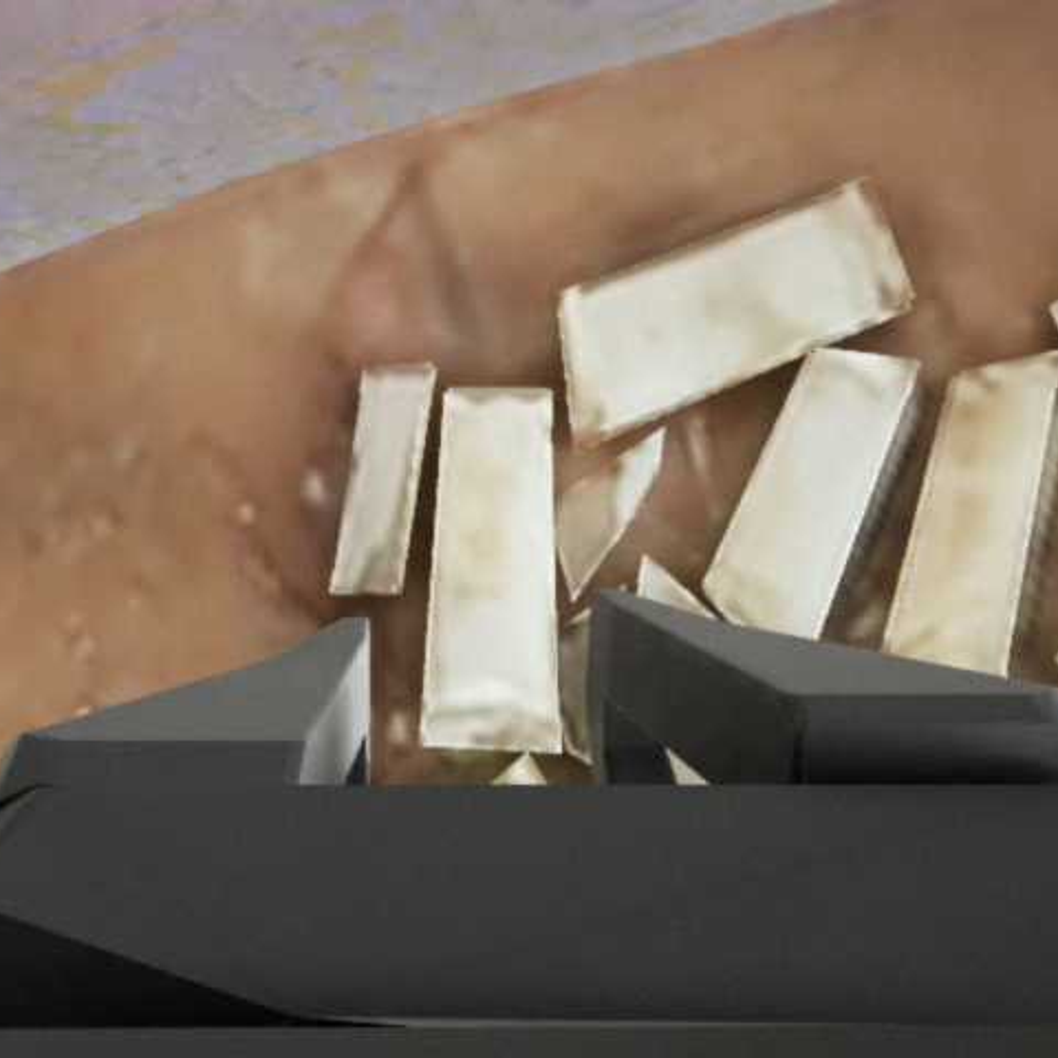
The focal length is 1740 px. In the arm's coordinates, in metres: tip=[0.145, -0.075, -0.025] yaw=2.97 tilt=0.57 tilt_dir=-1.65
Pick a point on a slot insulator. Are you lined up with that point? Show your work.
Slot insulator: at (490, 640)
Spot straight below the gripper: (478, 665)
Offset right in the picture ≈ 0.002 m
Offset up in the picture ≈ 0.002 m
Picture right, in the arm's axes = (cos(yaw), sin(yaw)) = (cos(2.97), sin(2.97)) = (-0.985, 0.171)
Picture up, in the arm's axes = (-sin(yaw), cos(yaw)) = (-0.171, -0.985)
Move = offset right × picture right + offset up × picture up = 0.002 × (-0.985, 0.171) + 0.002 × (-0.171, -0.985) = (-0.002, -0.002) m
Goal = tip + move = (0.145, -0.075) + (-0.002, -0.002) = (0.143, -0.077) m
Length of the move = √((-0.002)² + (-0.002)²) = 0.003 m
Lined up (within 0.02 m)? 0.003 < 0.02, so yes
